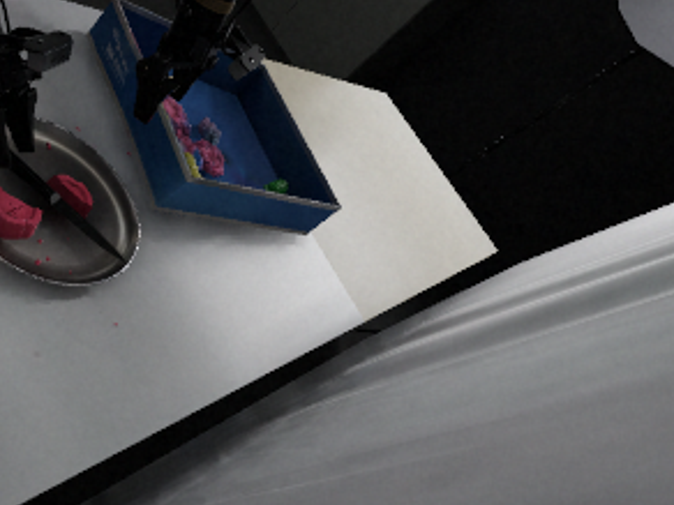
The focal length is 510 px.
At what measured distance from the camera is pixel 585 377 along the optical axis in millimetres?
445

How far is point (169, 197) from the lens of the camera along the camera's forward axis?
2.351 ft

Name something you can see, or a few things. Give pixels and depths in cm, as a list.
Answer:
- black knife [28, 178]: 54.8 cm

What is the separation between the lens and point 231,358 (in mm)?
704

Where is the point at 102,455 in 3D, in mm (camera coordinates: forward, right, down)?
(472, -239, 209)

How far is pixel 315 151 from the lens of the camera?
1.353m

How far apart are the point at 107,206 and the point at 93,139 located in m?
0.129

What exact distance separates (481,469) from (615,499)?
87 millimetres

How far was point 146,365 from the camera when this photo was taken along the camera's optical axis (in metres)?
0.576

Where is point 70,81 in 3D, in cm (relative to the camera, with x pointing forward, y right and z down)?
(73.3, -42.3, -27.6)

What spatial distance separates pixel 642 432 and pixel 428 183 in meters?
1.687

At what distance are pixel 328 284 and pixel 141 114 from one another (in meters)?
0.531

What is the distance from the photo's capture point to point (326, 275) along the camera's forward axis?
104.4 centimetres

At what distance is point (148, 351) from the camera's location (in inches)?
23.20

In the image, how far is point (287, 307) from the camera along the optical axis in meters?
0.878
